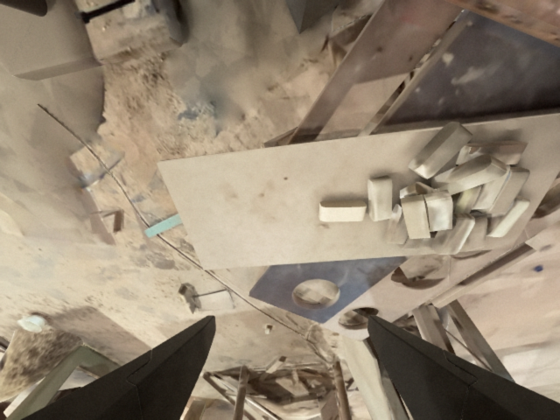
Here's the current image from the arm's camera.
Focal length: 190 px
Work out which of point 74,31 and the pale wood block seen at 327,210 is closer to the camera.
The pale wood block seen at 327,210.
Give me the range from the camera to point 459,143. Write numbers in words.
Two hundred eighteen millimetres.
Point 427,286 — depth? Write numbers in words.
Four hundred five millimetres.
Point 545,24 or point 299,283: which one is farther away from the camera?
Point 299,283.
Need depth of point 280,226 from the camera. Write numbers in words.
Three hundred five millimetres.
What's the camera's distance to point 535,5? Write numbers in words.
One hundred sixty-five millimetres.
From the pale wood block seen at 327,210, how far is point 545,24? Write numbers in words.
Two hundred fifty-eight millimetres.
